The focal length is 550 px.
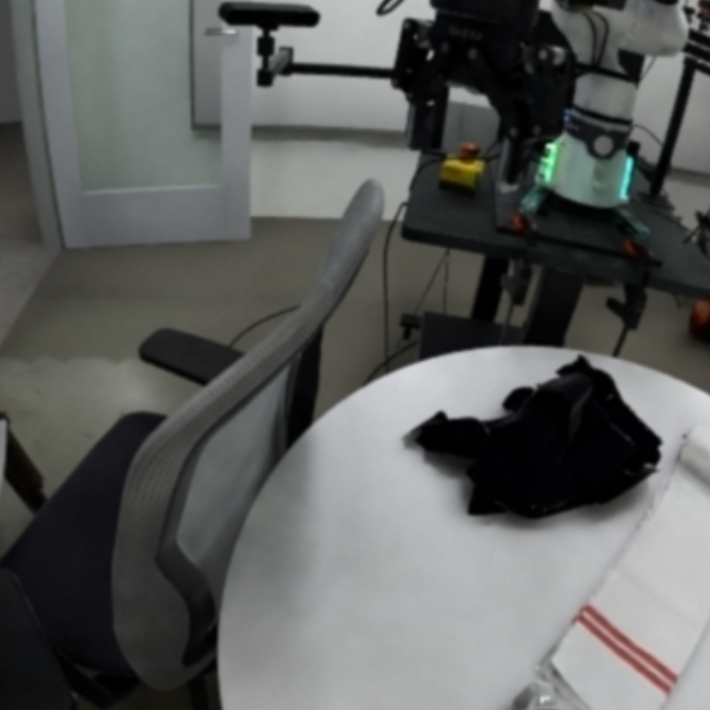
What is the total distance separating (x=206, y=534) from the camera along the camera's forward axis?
0.59m

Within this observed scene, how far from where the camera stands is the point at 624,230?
906mm

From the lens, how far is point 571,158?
2.852 feet

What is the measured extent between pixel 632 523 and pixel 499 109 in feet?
1.78

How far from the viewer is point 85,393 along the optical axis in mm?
1693

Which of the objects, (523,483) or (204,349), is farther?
(204,349)

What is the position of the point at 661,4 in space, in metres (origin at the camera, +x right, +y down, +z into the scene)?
(0.492, -0.533, 0.641)

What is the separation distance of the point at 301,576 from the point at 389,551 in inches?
3.95

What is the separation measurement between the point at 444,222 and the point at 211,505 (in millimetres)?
579

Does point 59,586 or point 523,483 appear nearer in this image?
point 523,483

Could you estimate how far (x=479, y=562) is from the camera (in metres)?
0.57

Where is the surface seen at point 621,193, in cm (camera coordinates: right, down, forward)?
(49.3, -28.7, 89.8)

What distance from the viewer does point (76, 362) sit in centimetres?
180.3

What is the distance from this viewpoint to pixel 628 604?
0.52 m

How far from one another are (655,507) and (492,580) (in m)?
0.26

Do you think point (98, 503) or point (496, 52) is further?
point (98, 503)

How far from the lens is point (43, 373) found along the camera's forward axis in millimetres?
1736
